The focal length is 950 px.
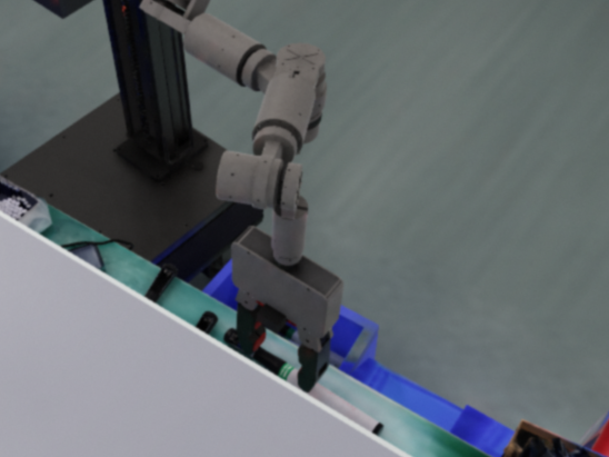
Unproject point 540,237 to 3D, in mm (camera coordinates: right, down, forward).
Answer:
(702, 29, 2877)

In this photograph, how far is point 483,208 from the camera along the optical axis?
295.1 cm

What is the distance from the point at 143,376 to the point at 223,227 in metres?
1.464

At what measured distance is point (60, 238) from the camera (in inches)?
73.26

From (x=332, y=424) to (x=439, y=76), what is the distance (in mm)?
2527

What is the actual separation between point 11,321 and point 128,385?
0.164 metres

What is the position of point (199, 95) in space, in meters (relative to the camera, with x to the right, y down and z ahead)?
(-0.361, -0.456, 3.282)

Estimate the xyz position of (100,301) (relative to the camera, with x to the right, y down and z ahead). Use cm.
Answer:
(-23.3, 8.3, 106.7)

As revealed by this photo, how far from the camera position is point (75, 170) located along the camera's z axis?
247.1cm

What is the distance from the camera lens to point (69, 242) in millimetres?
1854

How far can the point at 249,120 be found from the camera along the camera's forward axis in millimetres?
3200

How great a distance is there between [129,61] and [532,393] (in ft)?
4.412

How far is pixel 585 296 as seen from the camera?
2735 mm

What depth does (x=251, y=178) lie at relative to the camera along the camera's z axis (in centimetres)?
124.7

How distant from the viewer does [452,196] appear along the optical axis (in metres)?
2.983

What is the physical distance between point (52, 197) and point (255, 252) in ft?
3.805

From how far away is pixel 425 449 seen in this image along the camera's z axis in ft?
5.144

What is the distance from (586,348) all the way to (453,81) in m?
1.124
